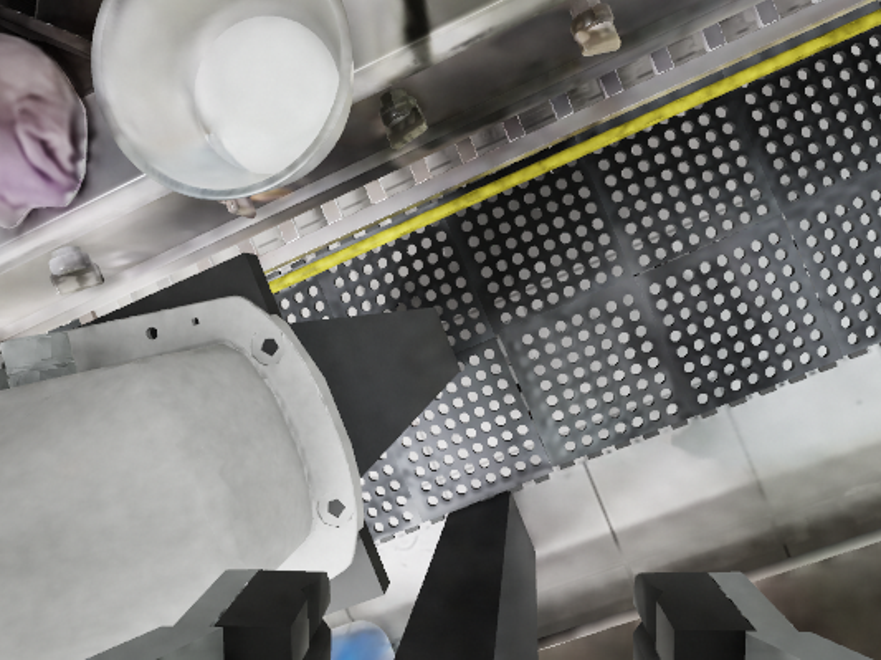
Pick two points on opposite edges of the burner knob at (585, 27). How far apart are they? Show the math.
Real size ~ 3.3 cm
Edges: (571, 32), (612, 20)
Apparent size = sqrt((612 - 571)**2 + (32 - 20)**2) = 43 px
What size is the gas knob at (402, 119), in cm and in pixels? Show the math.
Real size ~ 4.4 cm
Edges: (390, 89), (411, 140)
Apparent size = sqrt((411 - 390)**2 + (140 - 89)**2) = 55 px
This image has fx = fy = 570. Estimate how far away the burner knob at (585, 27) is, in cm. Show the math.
Depth = focal length * real size / apparent size = 570 * 3.3 / 43 = 43.7 cm
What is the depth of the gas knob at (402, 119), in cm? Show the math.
Depth = focal length * real size / apparent size = 570 * 4.4 / 55 = 45.6 cm
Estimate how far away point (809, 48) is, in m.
0.988
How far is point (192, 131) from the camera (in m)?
0.385
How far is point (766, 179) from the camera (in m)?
1.083
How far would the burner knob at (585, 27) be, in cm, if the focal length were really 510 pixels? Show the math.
Depth = focal length * real size / apparent size = 510 * 3.3 / 43 = 39.1 cm
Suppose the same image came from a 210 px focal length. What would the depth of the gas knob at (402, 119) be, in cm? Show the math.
Depth = focal length * real size / apparent size = 210 * 4.4 / 55 = 16.8 cm
